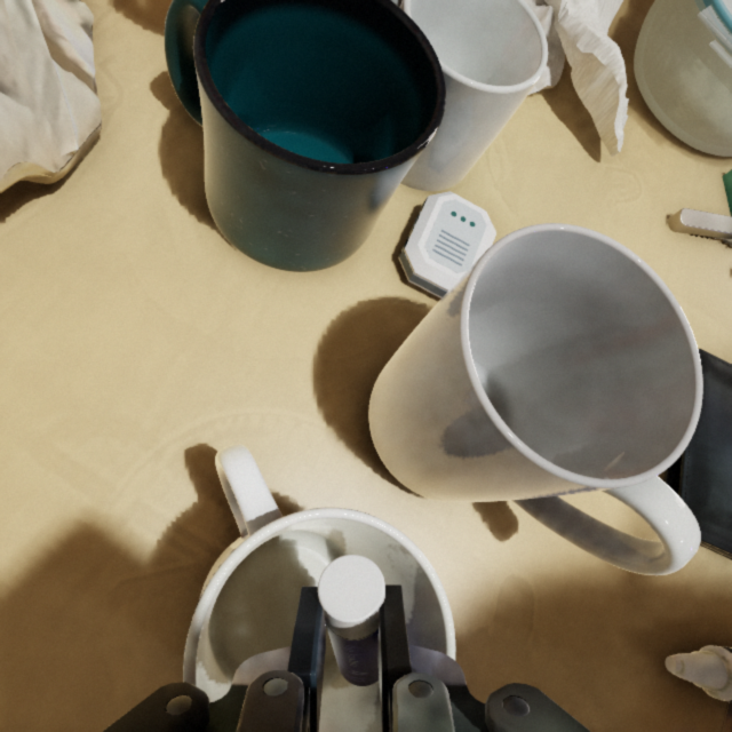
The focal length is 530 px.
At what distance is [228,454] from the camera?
0.179 meters

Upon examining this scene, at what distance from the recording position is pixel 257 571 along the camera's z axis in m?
0.232

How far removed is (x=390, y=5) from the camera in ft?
0.767

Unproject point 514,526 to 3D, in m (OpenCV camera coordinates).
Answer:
(0.077, 0.083, 0.276)

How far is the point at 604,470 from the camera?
18.5cm

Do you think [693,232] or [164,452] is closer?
[164,452]

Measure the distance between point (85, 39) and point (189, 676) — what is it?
30.2 centimetres

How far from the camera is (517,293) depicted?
0.225m

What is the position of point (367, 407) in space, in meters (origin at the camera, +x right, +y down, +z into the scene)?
(0.001, 0.021, 0.274)

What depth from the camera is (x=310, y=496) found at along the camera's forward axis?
0.253 m

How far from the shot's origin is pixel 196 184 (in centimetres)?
28.5

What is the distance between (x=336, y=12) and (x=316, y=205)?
96mm

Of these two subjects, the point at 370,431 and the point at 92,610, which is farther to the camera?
the point at 370,431

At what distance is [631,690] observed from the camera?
0.876 ft

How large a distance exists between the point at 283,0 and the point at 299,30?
16 mm

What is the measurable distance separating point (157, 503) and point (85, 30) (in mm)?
249

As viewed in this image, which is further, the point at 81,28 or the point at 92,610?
the point at 81,28
